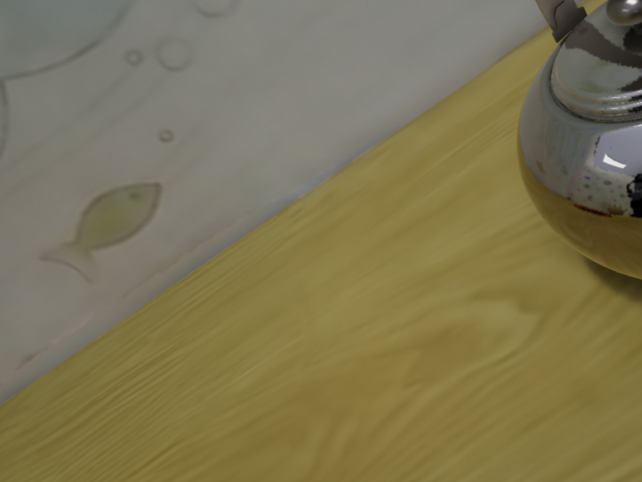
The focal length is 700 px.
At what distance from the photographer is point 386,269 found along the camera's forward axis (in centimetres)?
39.5

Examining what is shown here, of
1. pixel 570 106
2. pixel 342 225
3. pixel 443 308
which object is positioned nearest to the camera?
pixel 570 106

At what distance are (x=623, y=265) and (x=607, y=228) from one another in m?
0.022

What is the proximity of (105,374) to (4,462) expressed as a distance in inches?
3.76

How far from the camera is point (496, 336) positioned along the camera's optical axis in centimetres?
31.6

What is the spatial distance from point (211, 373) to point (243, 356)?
0.082 ft

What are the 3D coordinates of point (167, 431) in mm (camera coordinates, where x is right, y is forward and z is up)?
(-90, 419, -112)

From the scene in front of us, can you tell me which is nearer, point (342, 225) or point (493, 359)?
point (493, 359)

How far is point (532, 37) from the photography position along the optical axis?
458 millimetres

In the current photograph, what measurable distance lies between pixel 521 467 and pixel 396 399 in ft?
0.245

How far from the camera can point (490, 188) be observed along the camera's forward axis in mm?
385

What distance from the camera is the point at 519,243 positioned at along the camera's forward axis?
34.5cm

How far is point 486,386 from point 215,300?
0.231 metres

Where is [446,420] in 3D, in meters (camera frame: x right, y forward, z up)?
(0.055, 0.304, -0.078)

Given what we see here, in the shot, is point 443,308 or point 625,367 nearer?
point 625,367

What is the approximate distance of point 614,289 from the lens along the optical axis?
294 millimetres

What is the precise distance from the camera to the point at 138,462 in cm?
41.7

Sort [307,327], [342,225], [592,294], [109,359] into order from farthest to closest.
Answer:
[109,359], [342,225], [307,327], [592,294]

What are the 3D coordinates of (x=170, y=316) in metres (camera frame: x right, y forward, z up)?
(-0.107, 0.505, -0.053)

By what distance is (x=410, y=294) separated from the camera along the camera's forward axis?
0.369 m

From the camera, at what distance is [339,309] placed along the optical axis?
397mm

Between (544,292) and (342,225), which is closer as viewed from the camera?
(544,292)

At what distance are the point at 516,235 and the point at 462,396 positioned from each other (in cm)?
9.1
